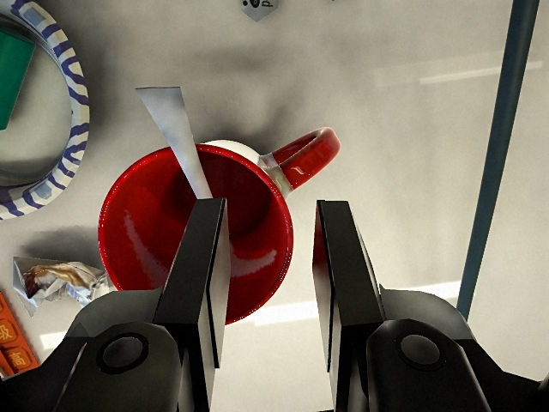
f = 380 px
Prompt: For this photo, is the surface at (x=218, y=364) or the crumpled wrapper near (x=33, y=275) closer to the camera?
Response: the surface at (x=218, y=364)

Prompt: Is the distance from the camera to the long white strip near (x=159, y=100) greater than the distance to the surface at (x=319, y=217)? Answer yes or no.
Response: yes

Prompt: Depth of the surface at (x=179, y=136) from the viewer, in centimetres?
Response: about 14.2 centimeters

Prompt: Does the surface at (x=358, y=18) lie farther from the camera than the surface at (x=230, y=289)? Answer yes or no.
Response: yes

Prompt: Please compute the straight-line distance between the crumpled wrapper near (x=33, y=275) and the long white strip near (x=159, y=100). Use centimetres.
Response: about 21.1 centimeters

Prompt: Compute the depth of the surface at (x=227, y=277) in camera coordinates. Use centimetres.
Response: about 8.6 centimeters

